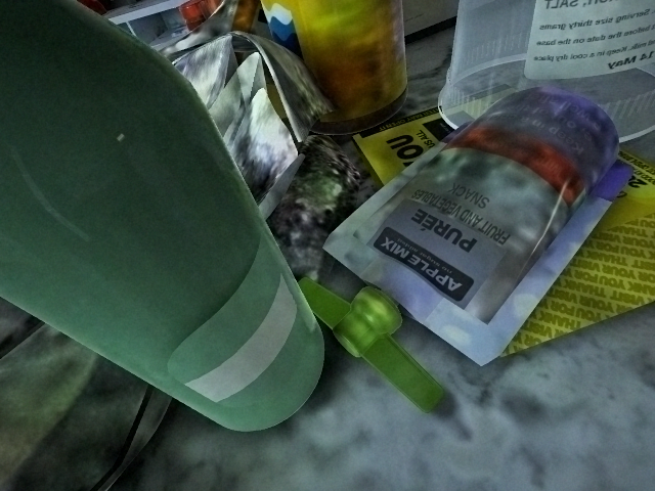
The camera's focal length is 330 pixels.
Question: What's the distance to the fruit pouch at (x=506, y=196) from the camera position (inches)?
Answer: Around 4.7 inches.

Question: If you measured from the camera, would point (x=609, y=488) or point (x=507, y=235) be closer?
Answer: Point (x=609, y=488).

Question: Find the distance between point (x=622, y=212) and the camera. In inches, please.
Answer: Around 5.0 inches.

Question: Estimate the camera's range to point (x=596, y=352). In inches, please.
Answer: I'd estimate 4.0 inches.

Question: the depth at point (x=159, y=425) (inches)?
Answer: 4.7 inches, roughly.

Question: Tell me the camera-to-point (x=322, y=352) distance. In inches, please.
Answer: It's about 4.5 inches away.

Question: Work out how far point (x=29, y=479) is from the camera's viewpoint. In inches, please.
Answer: Looks like 3.6 inches.

